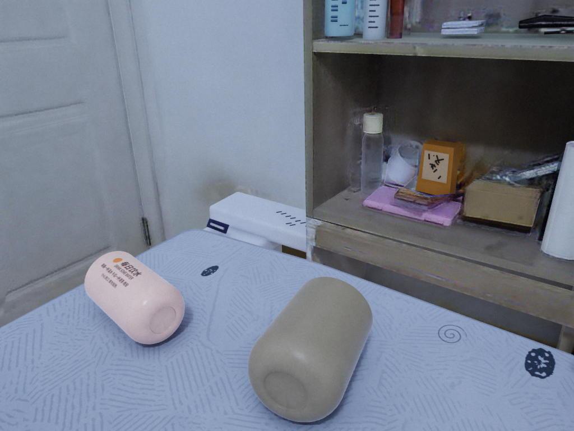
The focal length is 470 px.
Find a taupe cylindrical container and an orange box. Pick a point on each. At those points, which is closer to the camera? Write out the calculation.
Taupe cylindrical container: at (327, 354), depth ≈ 33.7 cm
Orange box: at (439, 181), depth ≈ 94.0 cm
Depths: 33.7 < 94.0
Closer to the camera: taupe cylindrical container
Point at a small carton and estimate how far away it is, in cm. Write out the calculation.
Position in the image: (520, 205)
Opposite edges: (462, 195), (541, 212)
Span in pixels = sqrt((541 - 462)^2 + (212 - 195)^2) = 81 px
Real span ≈ 13.9 cm
Distance from the camera = focal length * real span / span in pixels = 470 * 13.9 / 81 = 80.7 cm
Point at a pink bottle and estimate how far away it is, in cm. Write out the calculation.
Position in the image: (119, 293)
Opposite edges: (112, 319), (156, 273)
Span in pixels = sqrt((156 - 112)^2 + (319 - 273)^2) = 64 px
Real span ≈ 5.8 cm
Distance from the camera = focal length * real span / span in pixels = 470 * 5.8 / 64 = 42.6 cm
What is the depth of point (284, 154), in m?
1.399
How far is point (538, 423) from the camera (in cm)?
36.0
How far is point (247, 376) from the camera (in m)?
0.411
